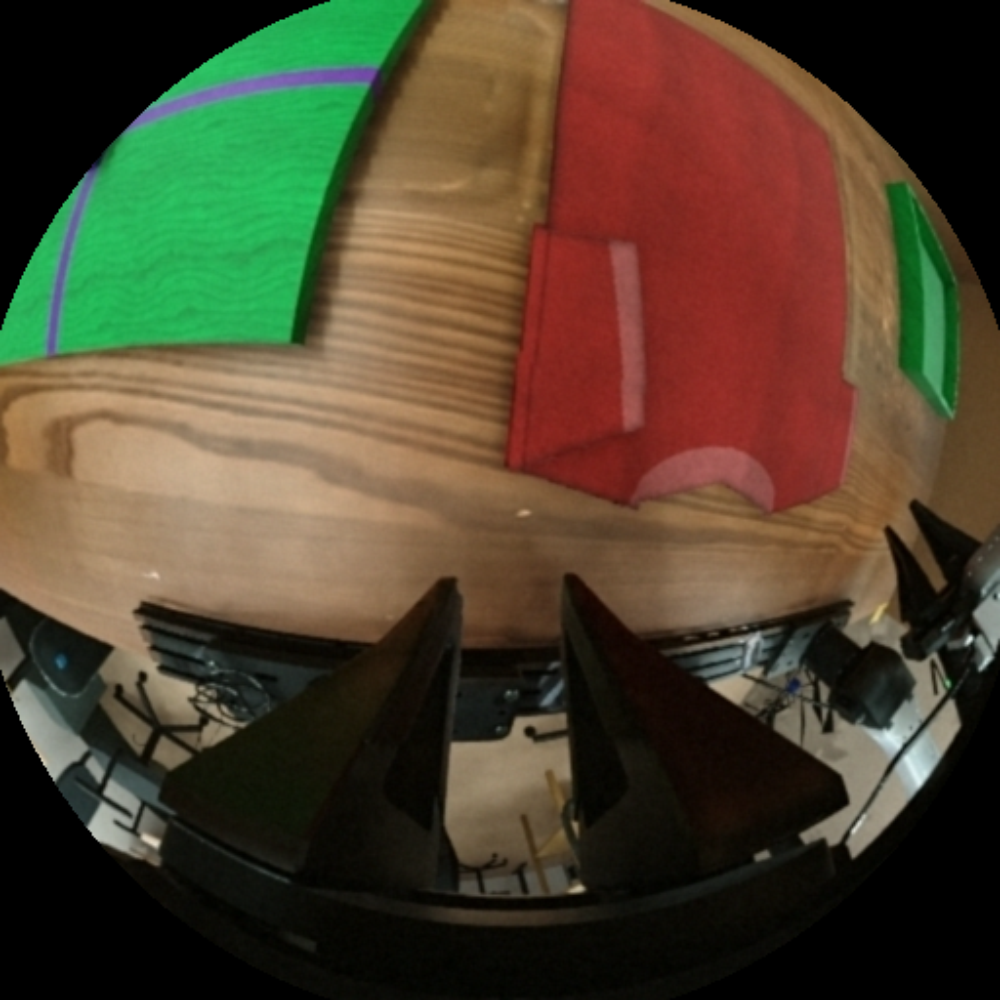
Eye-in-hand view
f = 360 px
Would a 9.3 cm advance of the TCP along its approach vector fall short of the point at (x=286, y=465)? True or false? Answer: False.
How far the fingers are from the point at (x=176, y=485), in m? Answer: 0.191 m.
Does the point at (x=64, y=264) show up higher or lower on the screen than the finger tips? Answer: Higher.
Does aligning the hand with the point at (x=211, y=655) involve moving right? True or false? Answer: False.
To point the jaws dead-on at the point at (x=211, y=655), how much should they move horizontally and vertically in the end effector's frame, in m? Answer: Left: 0.174 m, then down: 0.086 m.
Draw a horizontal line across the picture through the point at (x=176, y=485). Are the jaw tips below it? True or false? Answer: True.
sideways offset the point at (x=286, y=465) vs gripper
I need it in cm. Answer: Left: 11.0 cm.
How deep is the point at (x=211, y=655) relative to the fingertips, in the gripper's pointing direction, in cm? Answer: 1.3 cm.
